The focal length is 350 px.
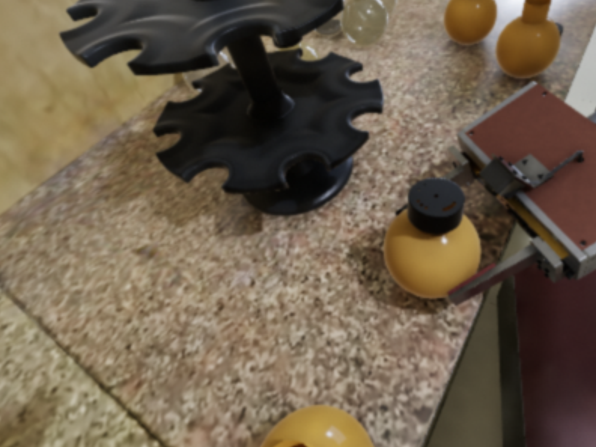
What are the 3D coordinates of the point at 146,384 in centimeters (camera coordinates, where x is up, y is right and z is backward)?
(-14.2, -12.7, -35.1)

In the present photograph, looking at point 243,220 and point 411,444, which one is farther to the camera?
point 243,220

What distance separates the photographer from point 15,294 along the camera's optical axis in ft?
1.525

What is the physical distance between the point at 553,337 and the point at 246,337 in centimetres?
75.2

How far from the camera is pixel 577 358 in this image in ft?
2.249

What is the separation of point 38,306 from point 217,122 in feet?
0.912

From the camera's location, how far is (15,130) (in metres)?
0.538

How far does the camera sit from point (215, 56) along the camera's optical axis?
0.217 m

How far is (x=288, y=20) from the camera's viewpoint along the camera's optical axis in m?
0.221

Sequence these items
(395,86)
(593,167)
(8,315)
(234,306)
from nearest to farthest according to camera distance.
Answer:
(593,167), (234,306), (8,315), (395,86)

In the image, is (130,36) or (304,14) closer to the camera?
(304,14)

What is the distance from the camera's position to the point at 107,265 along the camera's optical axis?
1.480ft

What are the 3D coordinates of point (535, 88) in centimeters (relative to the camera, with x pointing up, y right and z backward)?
(12.0, 21.0, -27.2)

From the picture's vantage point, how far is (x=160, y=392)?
0.343m

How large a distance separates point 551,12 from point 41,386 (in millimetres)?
841

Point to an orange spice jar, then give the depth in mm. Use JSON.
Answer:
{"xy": [464, 12], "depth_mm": 472}

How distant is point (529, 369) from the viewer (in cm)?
70.8

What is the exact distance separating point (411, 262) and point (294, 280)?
0.141m
